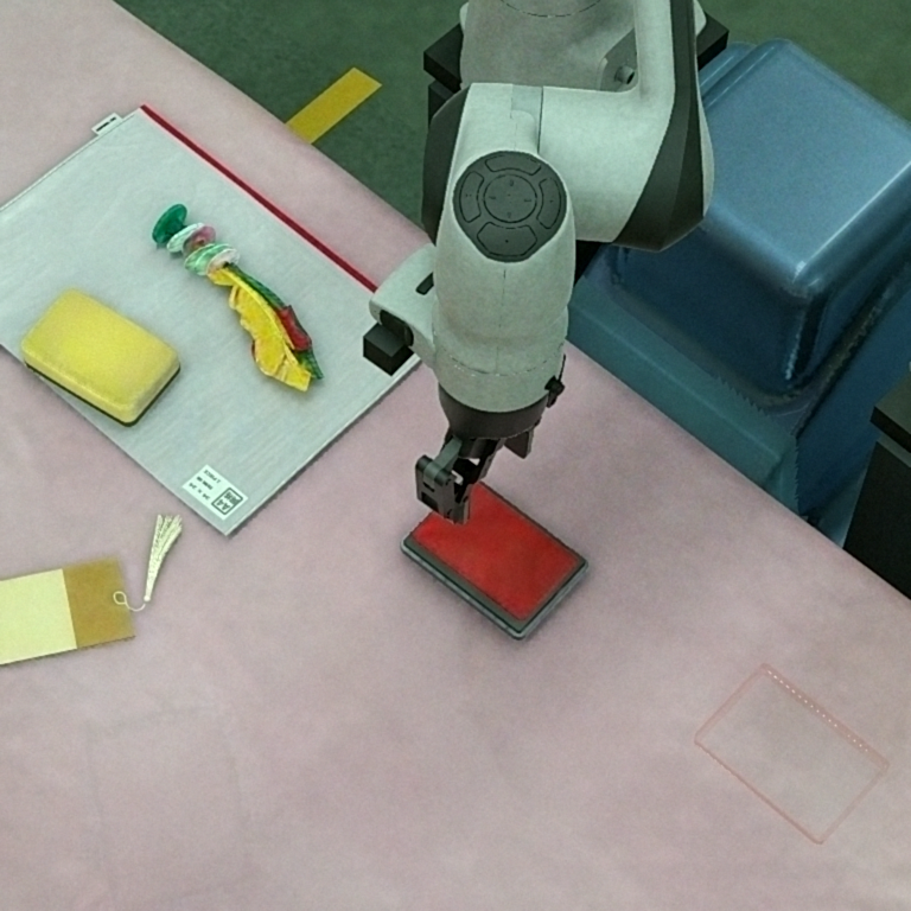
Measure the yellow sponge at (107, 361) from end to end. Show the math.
Actual span ≈ 11.3 cm
Edges: (40, 320), (161, 394)
Span in the image = √((161 - 40)² + (394 - 320)²) = 142 px
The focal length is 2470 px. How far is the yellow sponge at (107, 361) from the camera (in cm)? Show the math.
Distance from the camera = focal length × actual span / span in the image = 2470 × 11.3 / 142 = 196.6 cm
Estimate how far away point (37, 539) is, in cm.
190.2
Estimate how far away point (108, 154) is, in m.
2.07
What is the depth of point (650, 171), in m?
1.54
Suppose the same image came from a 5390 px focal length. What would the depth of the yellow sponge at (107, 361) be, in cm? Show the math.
Distance from the camera = focal length × actual span / span in the image = 5390 × 11.3 / 142 = 428.9 cm
